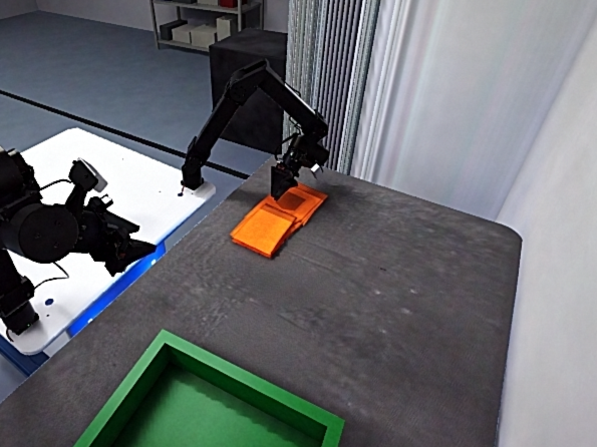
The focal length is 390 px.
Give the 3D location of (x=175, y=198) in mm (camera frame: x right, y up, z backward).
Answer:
(-392, 82, -1150)

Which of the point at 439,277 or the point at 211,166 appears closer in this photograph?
the point at 439,277

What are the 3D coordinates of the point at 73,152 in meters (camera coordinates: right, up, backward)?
(-0.820, 0.258, -1.270)

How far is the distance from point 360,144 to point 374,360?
4.626ft

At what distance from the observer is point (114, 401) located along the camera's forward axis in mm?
651

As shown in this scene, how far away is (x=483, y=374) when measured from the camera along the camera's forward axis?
2.805 feet

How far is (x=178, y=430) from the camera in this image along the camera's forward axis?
696 mm

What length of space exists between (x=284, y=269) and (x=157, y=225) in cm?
38.2

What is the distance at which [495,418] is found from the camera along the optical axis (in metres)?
0.796

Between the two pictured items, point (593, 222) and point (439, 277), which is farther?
point (439, 277)

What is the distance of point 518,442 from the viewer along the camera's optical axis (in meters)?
0.682

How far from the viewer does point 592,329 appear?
569 mm

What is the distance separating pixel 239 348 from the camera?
0.828 m

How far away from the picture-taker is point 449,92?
156.3 cm

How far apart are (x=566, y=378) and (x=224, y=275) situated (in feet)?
2.112

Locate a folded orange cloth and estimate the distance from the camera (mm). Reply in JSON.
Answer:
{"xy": [274, 230], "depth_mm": 1065}

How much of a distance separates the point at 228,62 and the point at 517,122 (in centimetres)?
168.4

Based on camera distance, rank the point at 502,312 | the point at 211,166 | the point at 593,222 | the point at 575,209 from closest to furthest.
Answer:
the point at 593,222
the point at 575,209
the point at 502,312
the point at 211,166
